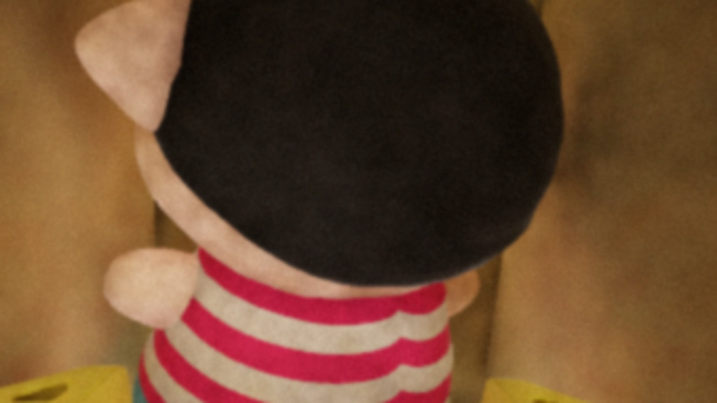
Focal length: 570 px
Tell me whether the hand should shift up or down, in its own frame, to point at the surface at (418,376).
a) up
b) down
b) down
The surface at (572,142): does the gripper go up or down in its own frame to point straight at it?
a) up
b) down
a) up
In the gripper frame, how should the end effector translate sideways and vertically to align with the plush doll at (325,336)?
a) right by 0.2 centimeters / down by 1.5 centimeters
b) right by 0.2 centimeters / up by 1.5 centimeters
a) right by 0.2 centimeters / down by 1.5 centimeters
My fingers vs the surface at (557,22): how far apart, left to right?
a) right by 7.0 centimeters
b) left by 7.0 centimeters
a) right by 7.0 centimeters
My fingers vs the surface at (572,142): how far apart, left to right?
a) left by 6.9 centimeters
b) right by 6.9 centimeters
b) right by 6.9 centimeters
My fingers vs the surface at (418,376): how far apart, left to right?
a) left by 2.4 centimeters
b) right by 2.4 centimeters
b) right by 2.4 centimeters
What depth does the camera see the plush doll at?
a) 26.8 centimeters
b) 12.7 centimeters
b) 12.7 centimeters
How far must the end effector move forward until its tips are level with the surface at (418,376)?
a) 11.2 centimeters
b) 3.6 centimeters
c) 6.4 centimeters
b) 3.6 centimeters
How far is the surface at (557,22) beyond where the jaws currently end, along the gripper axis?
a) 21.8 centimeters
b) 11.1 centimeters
b) 11.1 centimeters
